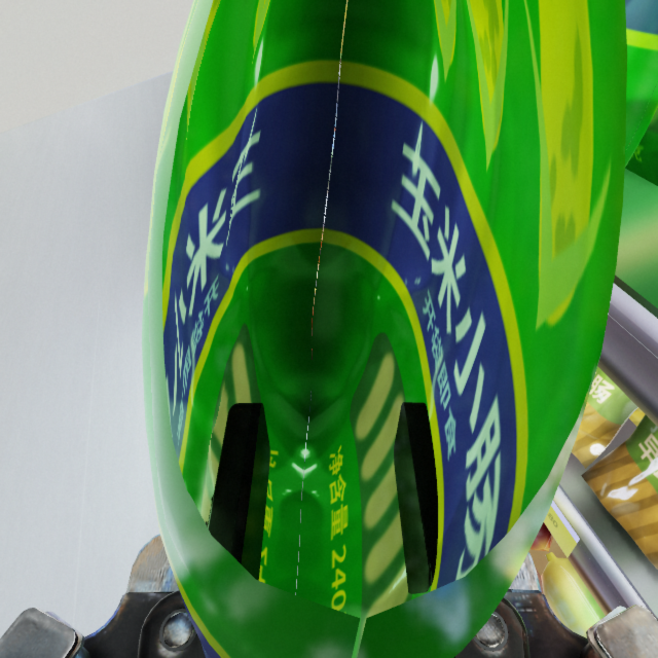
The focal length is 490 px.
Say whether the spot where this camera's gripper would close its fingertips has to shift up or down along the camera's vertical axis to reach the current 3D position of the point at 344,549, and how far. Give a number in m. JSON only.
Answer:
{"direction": "down", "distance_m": 0.046}

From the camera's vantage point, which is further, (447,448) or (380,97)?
(380,97)

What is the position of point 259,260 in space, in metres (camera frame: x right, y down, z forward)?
(-0.019, -0.018, 0.132)

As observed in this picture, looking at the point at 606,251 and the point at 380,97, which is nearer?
the point at 606,251

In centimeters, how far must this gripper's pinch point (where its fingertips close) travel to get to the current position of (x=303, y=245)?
5.2

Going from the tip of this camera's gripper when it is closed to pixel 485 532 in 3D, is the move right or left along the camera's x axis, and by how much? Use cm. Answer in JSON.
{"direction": "right", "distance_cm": 1.6}

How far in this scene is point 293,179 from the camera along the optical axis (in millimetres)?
121

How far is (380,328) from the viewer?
140 millimetres

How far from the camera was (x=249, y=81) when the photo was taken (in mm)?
85

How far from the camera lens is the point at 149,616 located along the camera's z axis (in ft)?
0.235

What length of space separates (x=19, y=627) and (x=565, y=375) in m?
0.077

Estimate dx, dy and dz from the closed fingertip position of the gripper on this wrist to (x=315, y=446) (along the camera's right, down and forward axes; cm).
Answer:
(-0.6, 2.4, 7.9)

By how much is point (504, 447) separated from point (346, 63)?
0.090 m

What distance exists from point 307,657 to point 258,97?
0.096 meters

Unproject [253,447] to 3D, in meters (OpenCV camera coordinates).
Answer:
(-0.015, 0.023, 0.095)

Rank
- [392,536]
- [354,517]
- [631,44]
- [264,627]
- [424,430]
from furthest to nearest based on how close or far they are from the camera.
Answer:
[631,44] → [354,517] → [392,536] → [424,430] → [264,627]

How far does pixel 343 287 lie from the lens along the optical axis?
0.147 m

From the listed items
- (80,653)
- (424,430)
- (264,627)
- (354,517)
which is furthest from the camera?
(354,517)

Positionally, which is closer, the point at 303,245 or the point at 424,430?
the point at 424,430

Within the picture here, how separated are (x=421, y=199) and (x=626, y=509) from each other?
34.2 cm

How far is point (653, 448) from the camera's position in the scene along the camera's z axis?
329 millimetres

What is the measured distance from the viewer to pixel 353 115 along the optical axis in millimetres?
113

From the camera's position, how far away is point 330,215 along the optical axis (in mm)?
131

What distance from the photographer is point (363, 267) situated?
0.447 feet

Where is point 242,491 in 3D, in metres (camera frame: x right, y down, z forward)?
(-0.016, 0.029, 0.088)

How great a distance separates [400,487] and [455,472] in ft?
0.105

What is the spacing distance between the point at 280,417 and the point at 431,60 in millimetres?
128
